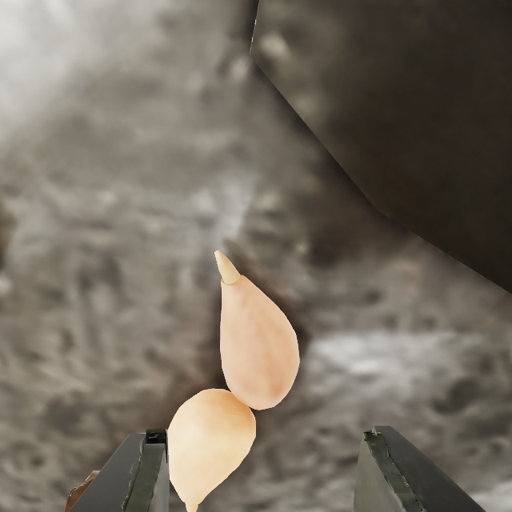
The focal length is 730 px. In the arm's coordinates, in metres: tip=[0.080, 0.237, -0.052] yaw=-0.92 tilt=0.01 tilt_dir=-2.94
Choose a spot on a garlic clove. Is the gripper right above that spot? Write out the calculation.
Garlic clove: pixel (209, 417)
Spot straight below the gripper: (258, 384)
Gap right in the image ≈ -0.008 m
Gap up in the image ≈ -0.008 m
Image right, in the arm's axes = (cos(yaw), sin(yaw)) = (cos(-0.92), sin(-0.92)) = (0.606, -0.796)
Image up, in the arm's axes = (-sin(yaw), cos(yaw)) = (0.796, 0.606)
Move = gap right · image right + gap up · image up = -0.008 · (0.606, -0.796) + (-0.008) · (0.796, 0.606) = (-0.011, 0.002) m
Target = tip + move = (0.080, 0.237) + (-0.011, 0.002) = (0.069, 0.239) m
Length of the move = √((-0.011)² + 0.002²) = 0.011 m
Lined up (within 0.02 m)? 0.011 < 0.02, so yes
